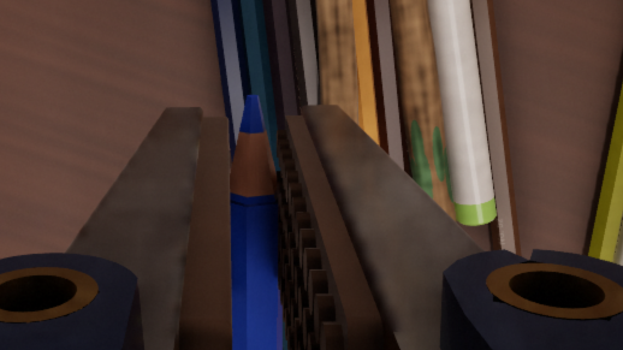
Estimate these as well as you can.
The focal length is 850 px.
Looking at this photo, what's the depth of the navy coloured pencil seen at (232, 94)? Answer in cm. 23.6 cm
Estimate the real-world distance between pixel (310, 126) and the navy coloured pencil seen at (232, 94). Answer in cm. 14.9 cm
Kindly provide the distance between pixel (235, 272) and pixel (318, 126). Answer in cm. 2.1 cm
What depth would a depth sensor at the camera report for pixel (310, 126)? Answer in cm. 9.0 cm
